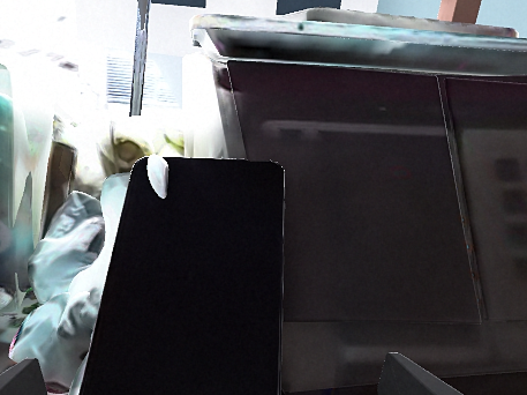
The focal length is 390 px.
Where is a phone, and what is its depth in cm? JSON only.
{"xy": [203, 347], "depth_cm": 16.1}
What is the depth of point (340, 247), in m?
0.193
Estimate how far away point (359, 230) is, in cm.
19.6
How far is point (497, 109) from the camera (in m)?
0.216
